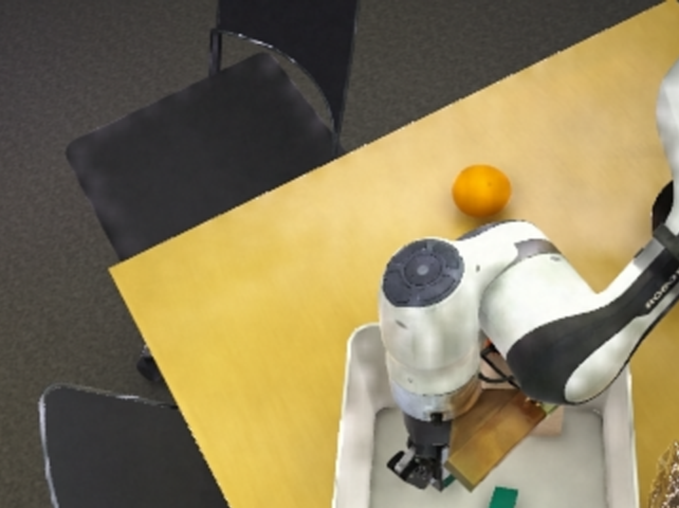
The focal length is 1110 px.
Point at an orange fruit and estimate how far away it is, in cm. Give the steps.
Position in the image: (486, 182)
Edges: (451, 191), (511, 191)
Span in pixels = 511 − 451 = 60 px
Actual span ≈ 7.6 cm
Distance = focal length × actual span ÷ span in pixels = 1110 × 7.6 ÷ 60 = 140.6 cm
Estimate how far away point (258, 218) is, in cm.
153.7
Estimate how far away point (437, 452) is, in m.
1.14
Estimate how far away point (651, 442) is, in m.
1.24
